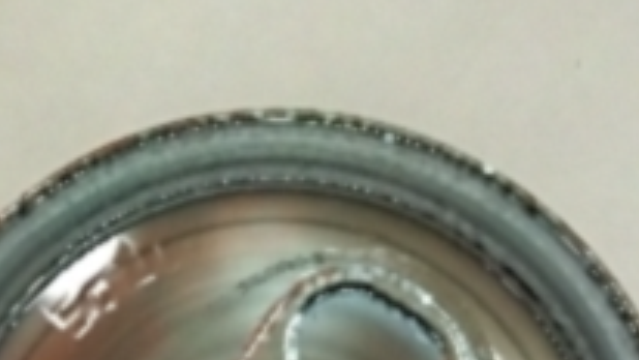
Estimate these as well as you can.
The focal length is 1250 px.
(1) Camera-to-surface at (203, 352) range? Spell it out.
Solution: eighty-four millimetres
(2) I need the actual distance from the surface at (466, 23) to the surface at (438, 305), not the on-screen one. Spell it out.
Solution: one hundred thirty-two millimetres
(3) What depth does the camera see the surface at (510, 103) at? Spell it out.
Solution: two hundred seven millimetres
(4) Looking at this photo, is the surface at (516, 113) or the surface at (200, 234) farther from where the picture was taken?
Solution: the surface at (516, 113)
